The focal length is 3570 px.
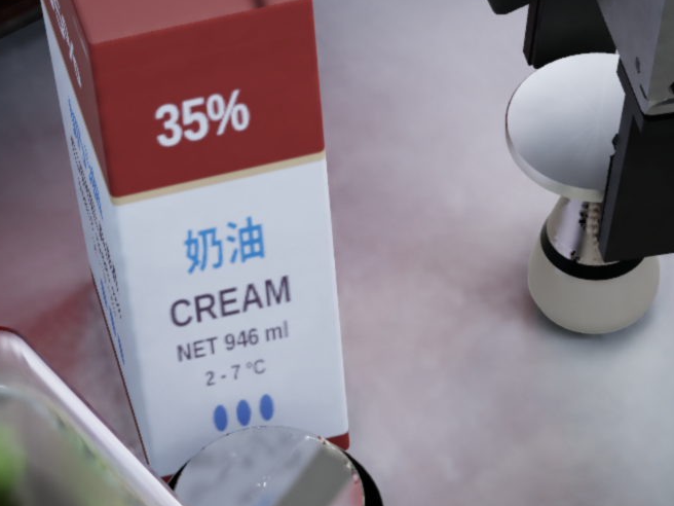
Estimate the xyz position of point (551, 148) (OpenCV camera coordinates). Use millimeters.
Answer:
(66, -32, 1090)

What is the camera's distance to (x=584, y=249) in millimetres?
1124

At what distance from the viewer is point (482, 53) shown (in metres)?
1.23

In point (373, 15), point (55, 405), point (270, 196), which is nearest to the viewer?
point (55, 405)

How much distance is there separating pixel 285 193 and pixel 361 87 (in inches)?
7.95

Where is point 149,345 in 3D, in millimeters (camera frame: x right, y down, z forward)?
(-56, 27, 1060)

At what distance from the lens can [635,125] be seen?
1028mm

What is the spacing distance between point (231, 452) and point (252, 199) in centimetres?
9.1

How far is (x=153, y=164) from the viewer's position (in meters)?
1.00

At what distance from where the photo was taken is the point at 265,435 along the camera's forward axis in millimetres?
1078

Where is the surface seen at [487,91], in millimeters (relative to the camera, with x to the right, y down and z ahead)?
(52, -55, 1221)

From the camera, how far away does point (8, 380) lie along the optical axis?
950 millimetres

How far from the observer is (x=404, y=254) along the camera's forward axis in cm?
117.5

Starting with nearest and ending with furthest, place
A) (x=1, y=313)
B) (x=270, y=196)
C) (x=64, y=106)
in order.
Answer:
(x=270, y=196) → (x=64, y=106) → (x=1, y=313)

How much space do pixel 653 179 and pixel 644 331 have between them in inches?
4.39

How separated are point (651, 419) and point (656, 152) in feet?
0.39

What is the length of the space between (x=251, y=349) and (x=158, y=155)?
9.4 cm

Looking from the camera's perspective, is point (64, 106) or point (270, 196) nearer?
point (270, 196)

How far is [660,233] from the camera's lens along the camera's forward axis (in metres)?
1.07

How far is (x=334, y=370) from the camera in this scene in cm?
109.0

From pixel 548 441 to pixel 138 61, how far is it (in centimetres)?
22.3

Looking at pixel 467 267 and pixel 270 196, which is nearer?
pixel 270 196
